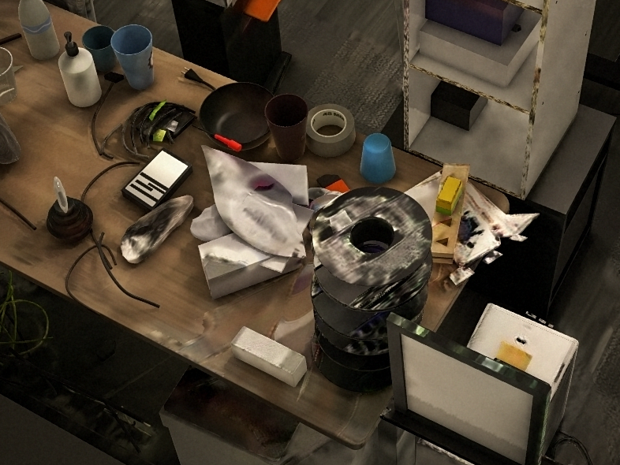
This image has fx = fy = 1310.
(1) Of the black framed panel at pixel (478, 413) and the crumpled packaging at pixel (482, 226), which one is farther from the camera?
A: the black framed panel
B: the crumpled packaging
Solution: B
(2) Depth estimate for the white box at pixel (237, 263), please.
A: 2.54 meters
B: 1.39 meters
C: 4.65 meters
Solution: A
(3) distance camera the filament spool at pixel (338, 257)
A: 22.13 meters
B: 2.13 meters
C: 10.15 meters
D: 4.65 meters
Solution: B
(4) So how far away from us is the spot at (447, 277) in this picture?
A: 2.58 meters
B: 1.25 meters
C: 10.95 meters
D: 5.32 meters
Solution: A
